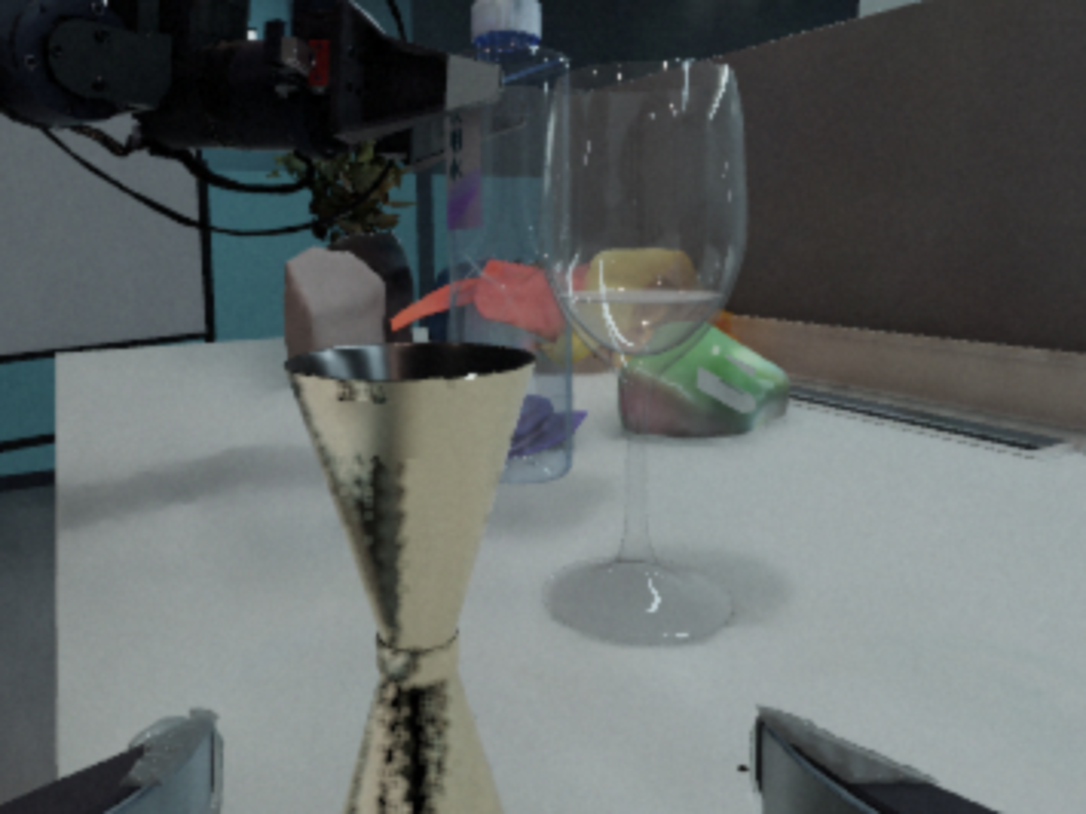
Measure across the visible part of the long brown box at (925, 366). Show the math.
Real size ≈ 6.4 cm
Endpoints: (920, 413), (929, 337)
Apparent size = √((929 − 920)² + (413 − 337)²) = 77 px
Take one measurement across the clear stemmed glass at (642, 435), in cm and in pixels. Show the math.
Real size ≈ 20.2 cm
Endpoints: (642, 61), (642, 642)
Apparent size = 642 − 61 = 581 px
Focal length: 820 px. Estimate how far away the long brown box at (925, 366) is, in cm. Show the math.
Distance from the camera = focal length × real size / apparent size = 820 × 6.4 / 77 = 68.2 cm
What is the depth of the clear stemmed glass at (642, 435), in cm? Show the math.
Distance from the camera = focal length × real size / apparent size = 820 × 20.2 / 581 = 28.5 cm
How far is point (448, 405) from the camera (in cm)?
12.4
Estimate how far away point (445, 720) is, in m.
0.143
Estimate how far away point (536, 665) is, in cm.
27.8
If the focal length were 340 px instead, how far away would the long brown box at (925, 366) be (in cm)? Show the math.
Distance from the camera = focal length × real size / apparent size = 340 × 6.4 / 77 = 28.3 cm
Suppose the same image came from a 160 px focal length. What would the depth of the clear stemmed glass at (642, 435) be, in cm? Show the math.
Distance from the camera = focal length × real size / apparent size = 160 × 20.2 / 581 = 5.6 cm
